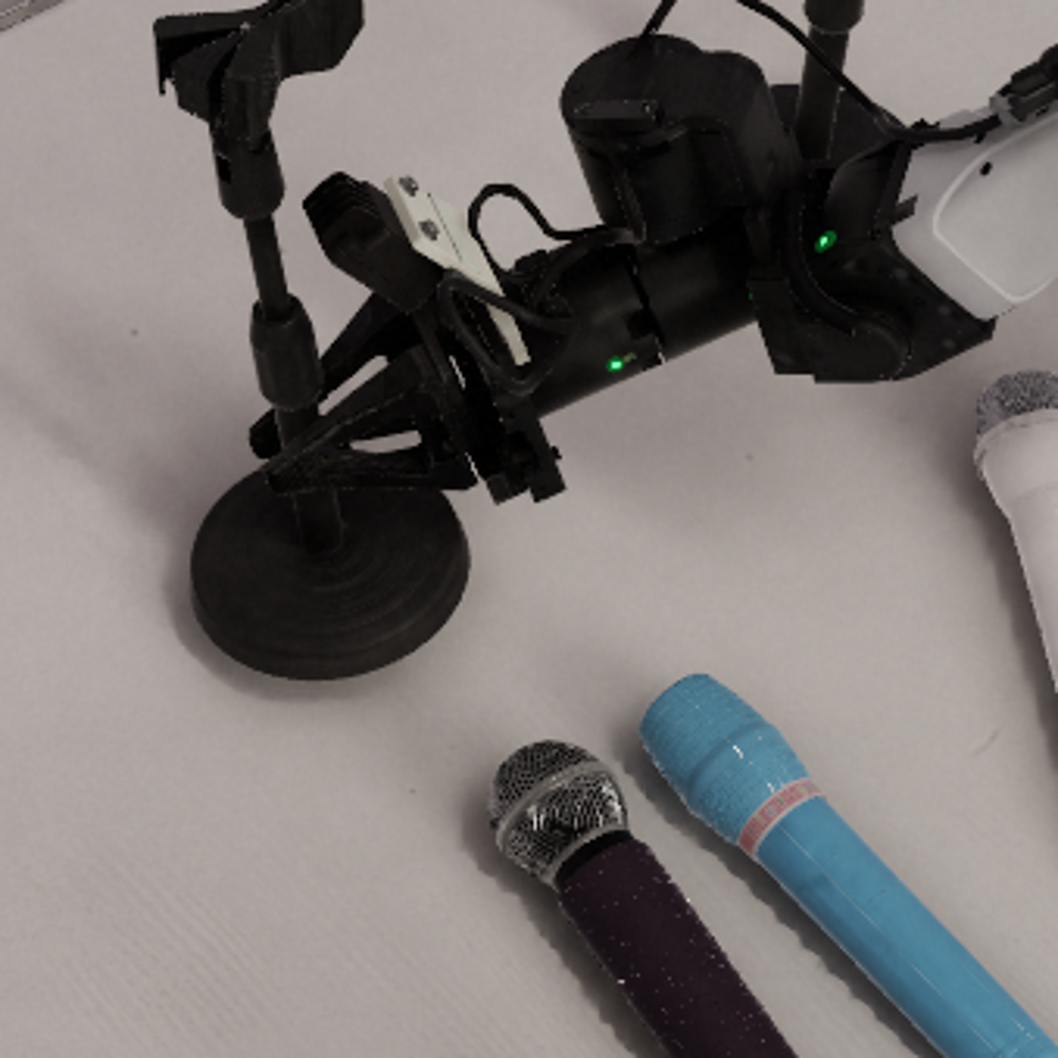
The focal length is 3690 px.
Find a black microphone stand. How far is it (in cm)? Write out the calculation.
Pixel: (288, 560)
Edges: (191, 564), (461, 596)
Apparent size = √((461 − 191)² + (596 − 564)²) = 272 px
Physical size ≈ 10.8 cm
Distance from the camera = focal length × physical size / apparent size = 3690 × 10.8 / 272 = 146.5 cm
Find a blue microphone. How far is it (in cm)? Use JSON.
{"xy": [965, 1012], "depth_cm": 132.9}
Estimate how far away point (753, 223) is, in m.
1.340
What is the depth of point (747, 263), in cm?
137.6
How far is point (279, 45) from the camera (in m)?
1.275
